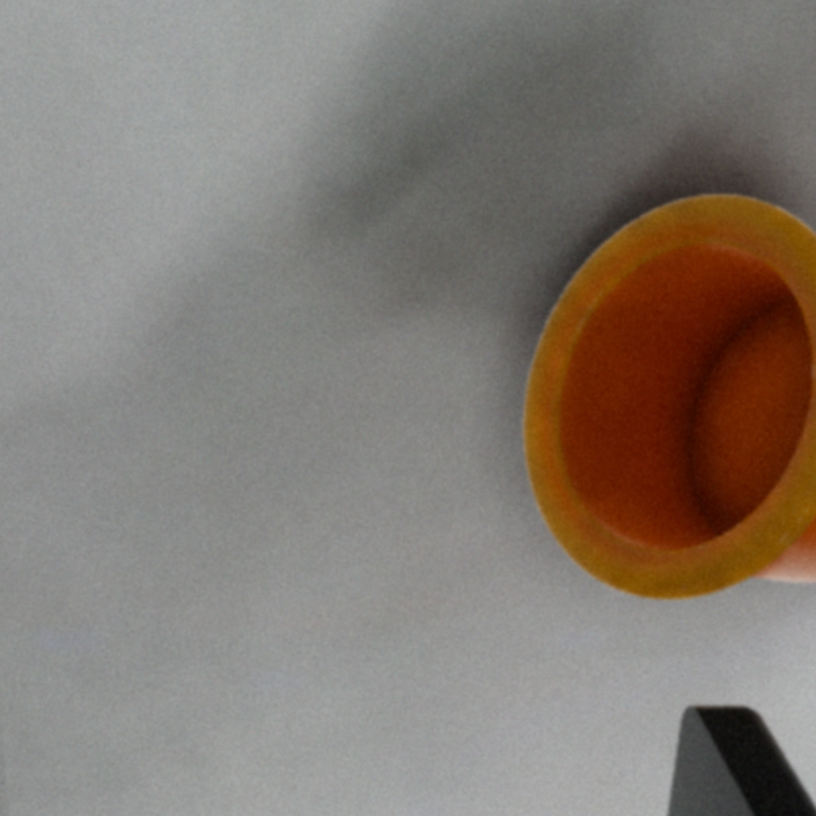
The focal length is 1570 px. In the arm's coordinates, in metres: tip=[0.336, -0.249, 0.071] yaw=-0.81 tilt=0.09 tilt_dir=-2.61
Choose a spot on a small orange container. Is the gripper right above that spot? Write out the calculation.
Small orange container: pixel (716, 467)
Going straight down, the gripper lands at: (313, 400)
Offset right in the picture ≈ 0.057 m
Offset up in the picture ≈ -0.004 m
Picture right, in the arm's axes = (cos(yaw), sin(yaw)) = (cos(-0.81), sin(-0.81)) = (0.689, -0.724)
Picture up, in the arm's axes = (-sin(yaw), cos(yaw)) = (0.724, 0.689)
Move = offset right · picture right + offset up · picture up = 0.057 · (0.689, -0.724) + (-0.004) · (0.724, 0.689) = (0.036, -0.044) m
New position = tip + move = (0.336, -0.249) + (0.036, -0.044) = (0.372, -0.293) m
Distance to move = √(0.036² + (-0.044)²) = 0.057 m
Lined up (within 0.02 m)? 0.057 ≥ 0.02, so no
